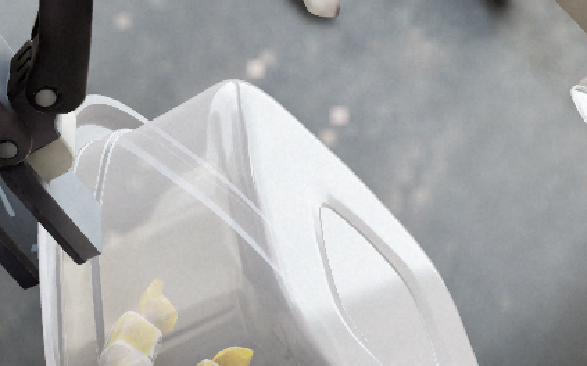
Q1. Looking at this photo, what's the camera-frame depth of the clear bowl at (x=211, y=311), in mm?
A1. approximately 285 millimetres

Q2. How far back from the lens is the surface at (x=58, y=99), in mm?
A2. approximately 272 millimetres

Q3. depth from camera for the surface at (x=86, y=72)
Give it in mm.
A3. approximately 269 millimetres

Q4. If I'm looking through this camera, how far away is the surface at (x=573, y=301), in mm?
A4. approximately 650 millimetres

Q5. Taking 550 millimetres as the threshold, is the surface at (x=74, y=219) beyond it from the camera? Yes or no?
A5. no

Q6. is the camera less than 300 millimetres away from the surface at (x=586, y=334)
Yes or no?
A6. no

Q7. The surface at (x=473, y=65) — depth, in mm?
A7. approximately 818 millimetres

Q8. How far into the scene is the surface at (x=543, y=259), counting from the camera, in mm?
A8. approximately 662 millimetres

